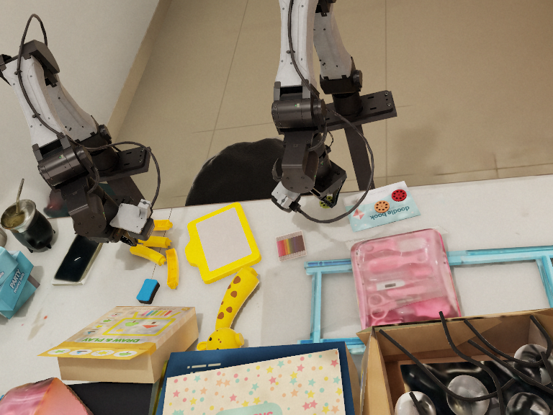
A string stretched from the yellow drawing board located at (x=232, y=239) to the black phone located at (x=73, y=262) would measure 377 mm.
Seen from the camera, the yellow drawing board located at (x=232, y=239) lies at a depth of 1233 mm.
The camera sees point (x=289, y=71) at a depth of 985 mm.
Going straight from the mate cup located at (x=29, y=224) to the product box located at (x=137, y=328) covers 449 mm.
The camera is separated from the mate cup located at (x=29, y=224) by 1308 mm.
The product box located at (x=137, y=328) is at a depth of 1028 mm.
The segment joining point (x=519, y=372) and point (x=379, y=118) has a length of 721 mm.
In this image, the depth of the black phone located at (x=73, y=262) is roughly 1321 mm.
